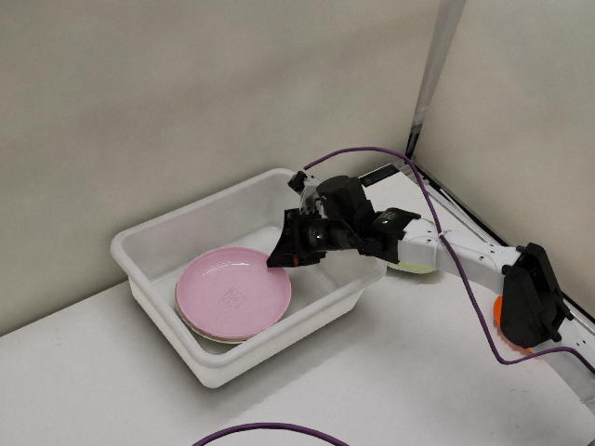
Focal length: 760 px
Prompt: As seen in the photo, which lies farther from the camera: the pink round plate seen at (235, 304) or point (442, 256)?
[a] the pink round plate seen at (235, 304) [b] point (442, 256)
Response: [a]

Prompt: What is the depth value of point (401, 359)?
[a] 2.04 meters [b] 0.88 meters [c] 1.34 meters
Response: [c]

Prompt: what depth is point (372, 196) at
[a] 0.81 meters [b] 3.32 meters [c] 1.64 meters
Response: [c]

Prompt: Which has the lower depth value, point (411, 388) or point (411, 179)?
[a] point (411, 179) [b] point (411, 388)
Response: [b]

